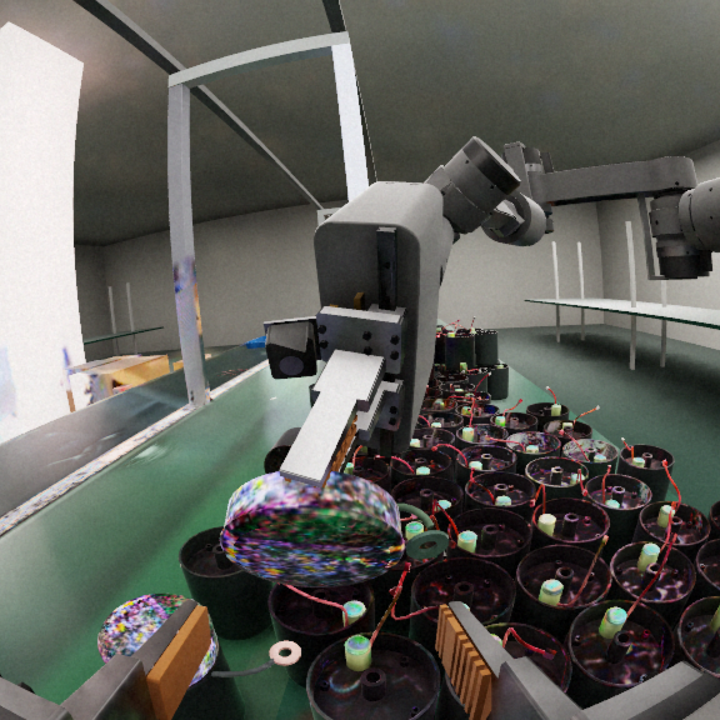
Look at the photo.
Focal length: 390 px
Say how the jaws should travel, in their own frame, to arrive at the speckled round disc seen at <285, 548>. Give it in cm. Left 1.5cm, up 1.3cm, forward 4.1cm.
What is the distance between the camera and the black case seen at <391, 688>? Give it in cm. Approximately 16.8cm.
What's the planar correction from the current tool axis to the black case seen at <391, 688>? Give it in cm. Right 3.9cm, down 10.2cm.
